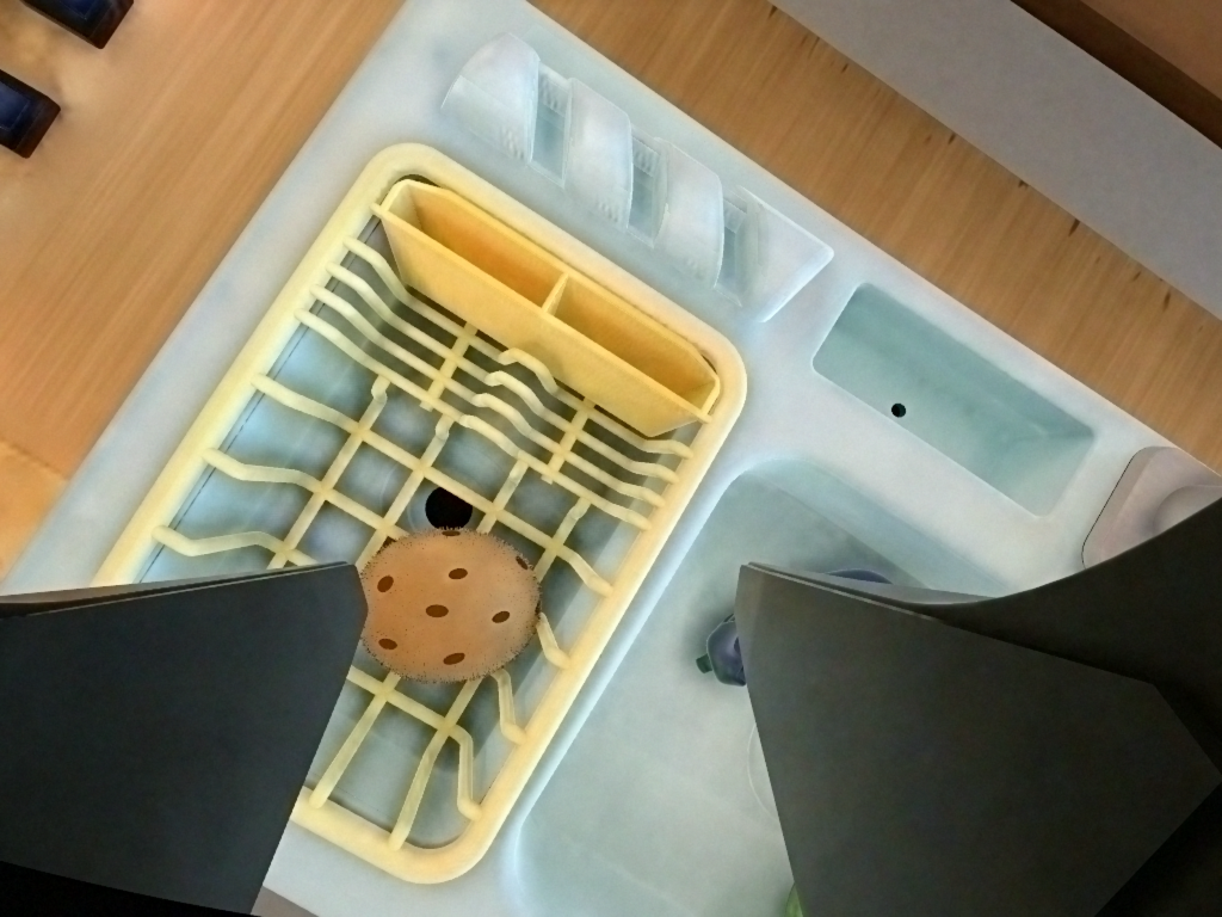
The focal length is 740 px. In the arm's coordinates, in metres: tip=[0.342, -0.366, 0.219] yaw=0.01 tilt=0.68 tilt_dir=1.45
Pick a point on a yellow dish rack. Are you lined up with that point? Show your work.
Yellow dish rack: pixel (633, 327)
Where the gripper would land, going straight down: (539, 522)
Offset right in the image ≈ 0.028 m
Offset up in the image ≈ 0.063 m
Image right, in the arm's axes = (cos(yaw), sin(yaw)) = (cos(0.01), sin(0.01)) = (1.000, 0.010)
Image up, in the arm's axes = (-sin(yaw), cos(yaw)) = (-0.010, 1.000)
Move = offset right × image right + offset up × image up = 0.028 × (1.000, 0.010) + 0.063 × (-0.010, 1.000) = (0.027, 0.063) m
Goal = tip + move = (0.342, -0.366) + (0.027, 0.063) = (0.369, -0.303) m
Length of the move = √(0.027² + 0.063²) = 0.069 m
Lined up (within 0.02 m)? 0.069 ≥ 0.02, so no
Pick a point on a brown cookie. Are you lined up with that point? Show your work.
Brown cookie: pixel (464, 588)
Where the gripper would land, going straight down: (539, 522)
Offset right in the image ≈ -0.024 m
Offset up in the image ≈ -0.018 m
Image right, in the arm's axes = (cos(yaw), sin(yaw)) = (cos(0.01), sin(0.01)) = (1.000, 0.010)
Image up, in the arm's axes = (-sin(yaw), cos(yaw)) = (-0.010, 1.000)
Move = offset right × image right + offset up × image up = -0.024 × (1.000, 0.010) + (-0.018) × (-0.010, 1.000) = (-0.024, -0.018) m
Goal = tip + move = (0.342, -0.366) + (-0.024, -0.018) = (0.318, -0.384) m
Length of the move = √((-0.024)² + (-0.018)²) = 0.030 m
Lined up (within 0.02 m)? 0.030 ≥ 0.02, so no
